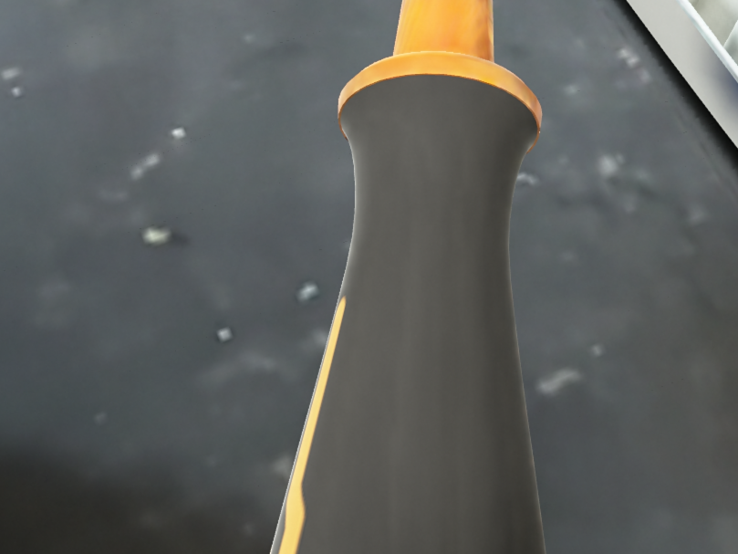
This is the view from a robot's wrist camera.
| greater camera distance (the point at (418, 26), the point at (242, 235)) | The point at (242, 235) |
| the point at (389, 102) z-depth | 11.1 cm |
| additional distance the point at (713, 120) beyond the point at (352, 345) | 15.4 cm |
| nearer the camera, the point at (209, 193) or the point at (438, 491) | The point at (438, 491) |
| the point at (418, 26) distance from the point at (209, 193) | 13.5 cm |
